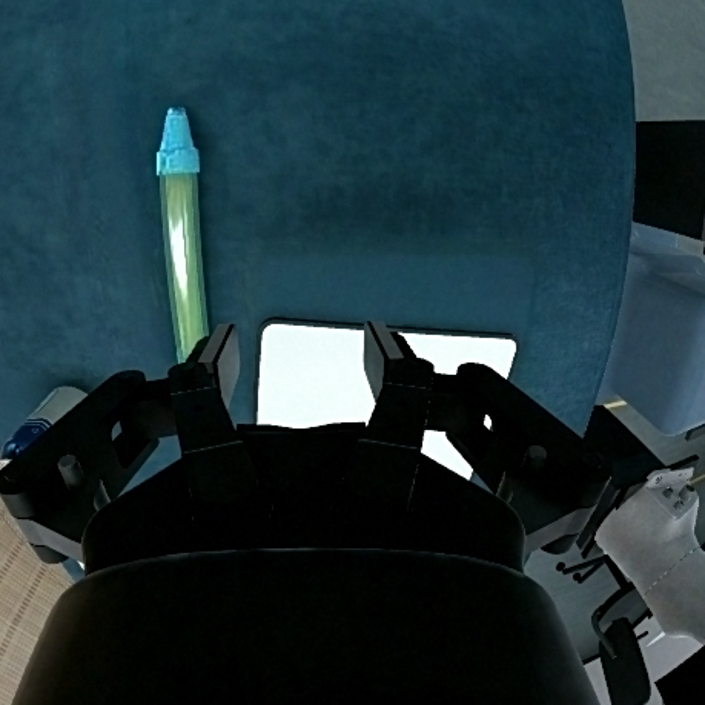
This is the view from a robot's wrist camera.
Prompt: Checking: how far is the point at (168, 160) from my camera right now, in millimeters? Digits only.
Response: 233

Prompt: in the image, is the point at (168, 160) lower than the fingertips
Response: no

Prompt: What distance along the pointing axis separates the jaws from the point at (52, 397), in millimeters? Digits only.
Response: 111

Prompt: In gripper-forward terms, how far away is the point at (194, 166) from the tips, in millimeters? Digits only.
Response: 116

